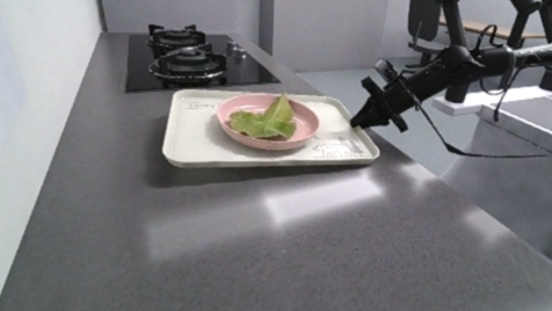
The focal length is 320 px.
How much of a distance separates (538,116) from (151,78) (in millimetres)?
1275

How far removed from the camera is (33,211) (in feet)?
1.49

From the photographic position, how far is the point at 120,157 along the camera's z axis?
0.57 metres

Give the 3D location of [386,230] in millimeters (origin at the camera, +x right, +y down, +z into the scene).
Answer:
(154, 103, 429)

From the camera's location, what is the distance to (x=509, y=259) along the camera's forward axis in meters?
0.39

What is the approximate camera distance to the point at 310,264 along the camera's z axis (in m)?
0.38

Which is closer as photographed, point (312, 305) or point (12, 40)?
point (312, 305)

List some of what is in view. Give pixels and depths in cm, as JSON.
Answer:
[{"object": "pink plate", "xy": [304, 124], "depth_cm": 65.4}, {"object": "green leafy vegetable", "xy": [252, 124], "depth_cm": 61.0}, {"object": "stove burner", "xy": [191, 56], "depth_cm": 98.5}]

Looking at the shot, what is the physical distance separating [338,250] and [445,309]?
0.13 m

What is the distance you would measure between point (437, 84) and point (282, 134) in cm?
30.7

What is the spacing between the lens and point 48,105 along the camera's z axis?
58.2 centimetres

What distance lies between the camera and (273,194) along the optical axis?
1.618 feet

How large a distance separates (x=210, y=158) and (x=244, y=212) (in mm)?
121

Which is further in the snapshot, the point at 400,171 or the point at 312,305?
the point at 400,171

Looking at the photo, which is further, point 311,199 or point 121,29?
point 121,29

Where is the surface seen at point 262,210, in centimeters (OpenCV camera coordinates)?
(-1.7, 7.8, 46.1)

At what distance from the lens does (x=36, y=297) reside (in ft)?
1.15

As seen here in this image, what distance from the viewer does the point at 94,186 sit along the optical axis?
50.3 centimetres
